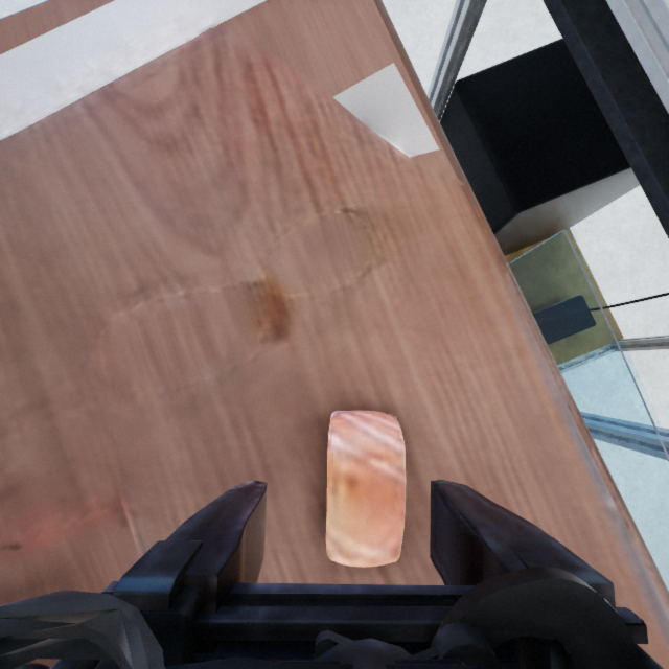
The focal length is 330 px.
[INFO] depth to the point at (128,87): 16 centimeters.
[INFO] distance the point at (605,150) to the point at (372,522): 43 centimeters.
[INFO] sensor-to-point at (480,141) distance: 35 centimeters.
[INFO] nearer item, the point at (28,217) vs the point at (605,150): The point at (28,217).
